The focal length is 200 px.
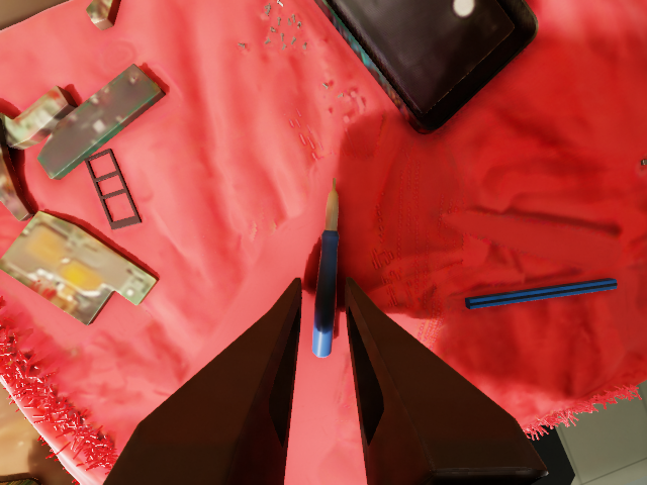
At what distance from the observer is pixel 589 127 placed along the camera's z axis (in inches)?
4.30

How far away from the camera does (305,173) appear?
109 millimetres

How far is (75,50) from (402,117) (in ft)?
0.56

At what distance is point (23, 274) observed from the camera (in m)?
0.10

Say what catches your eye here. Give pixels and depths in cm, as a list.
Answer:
- small circuit board (44, 108): 9.6 cm
- dark elongated slab (77, 144): 9.9 cm
- blue screwdriver (332, 211): 10.3 cm

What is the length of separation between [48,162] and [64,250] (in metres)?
0.04

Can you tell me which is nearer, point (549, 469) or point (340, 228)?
point (340, 228)

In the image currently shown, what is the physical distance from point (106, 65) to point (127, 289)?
115 millimetres

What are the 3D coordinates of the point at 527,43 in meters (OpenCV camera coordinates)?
(0.104, -0.102, 0.103)

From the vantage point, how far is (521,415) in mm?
134

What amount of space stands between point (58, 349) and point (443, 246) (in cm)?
21.9

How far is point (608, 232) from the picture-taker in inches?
4.58

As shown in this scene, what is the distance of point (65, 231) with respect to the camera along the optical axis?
0.337ft

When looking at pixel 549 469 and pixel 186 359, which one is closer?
pixel 186 359

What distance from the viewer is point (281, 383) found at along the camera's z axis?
81mm

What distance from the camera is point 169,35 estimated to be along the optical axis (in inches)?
4.00

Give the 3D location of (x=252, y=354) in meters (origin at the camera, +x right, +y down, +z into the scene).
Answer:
(-0.018, 0.029, 0.051)

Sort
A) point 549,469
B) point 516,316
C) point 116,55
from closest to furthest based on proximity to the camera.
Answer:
point 116,55 → point 516,316 → point 549,469
